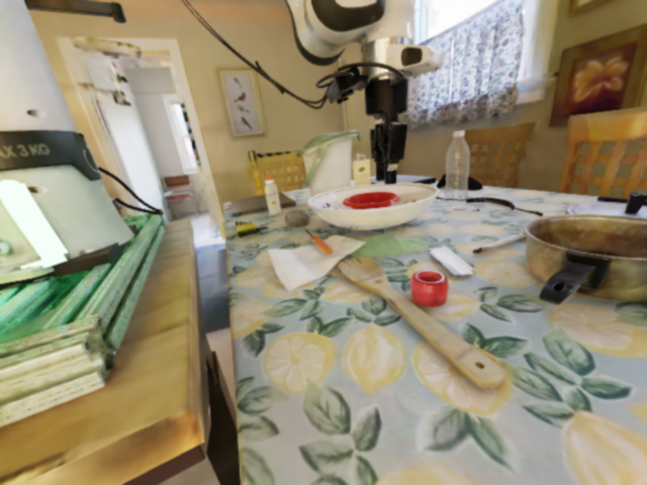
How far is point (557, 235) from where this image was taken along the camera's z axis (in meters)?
0.402

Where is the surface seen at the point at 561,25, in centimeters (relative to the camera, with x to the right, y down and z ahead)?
(117.0, -106.6, 126.4)

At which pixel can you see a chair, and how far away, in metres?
(476, 137), 1.515 metres

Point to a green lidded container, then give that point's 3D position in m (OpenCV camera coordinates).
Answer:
[332, 154], at (0.028, -0.288, 0.836)

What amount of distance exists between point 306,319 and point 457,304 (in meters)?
0.187

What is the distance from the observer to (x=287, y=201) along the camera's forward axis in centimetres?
101.8

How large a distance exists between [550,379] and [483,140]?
1.631 meters

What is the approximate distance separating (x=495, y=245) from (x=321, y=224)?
0.409 meters

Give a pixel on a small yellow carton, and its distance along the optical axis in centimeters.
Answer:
(361, 170), 96.8 centimeters

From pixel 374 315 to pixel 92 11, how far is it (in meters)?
0.984

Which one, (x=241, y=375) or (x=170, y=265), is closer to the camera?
(x=241, y=375)

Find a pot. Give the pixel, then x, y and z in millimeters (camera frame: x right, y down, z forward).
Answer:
[599,270], at (294, 30, 273)

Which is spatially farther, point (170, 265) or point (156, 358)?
point (170, 265)

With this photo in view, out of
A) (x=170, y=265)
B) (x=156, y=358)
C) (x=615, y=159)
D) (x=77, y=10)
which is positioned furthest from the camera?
(x=615, y=159)

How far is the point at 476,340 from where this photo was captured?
25.9 cm

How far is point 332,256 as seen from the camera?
1.628ft

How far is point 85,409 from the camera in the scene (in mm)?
155

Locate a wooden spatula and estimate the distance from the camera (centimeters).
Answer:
[487, 375], 21.0 centimeters

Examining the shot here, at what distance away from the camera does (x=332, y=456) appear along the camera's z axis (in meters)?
0.177

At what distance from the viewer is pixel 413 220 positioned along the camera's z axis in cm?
64.7

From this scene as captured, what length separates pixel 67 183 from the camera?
293 mm

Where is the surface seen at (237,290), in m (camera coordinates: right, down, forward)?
(-0.140, 0.078, 0.416)
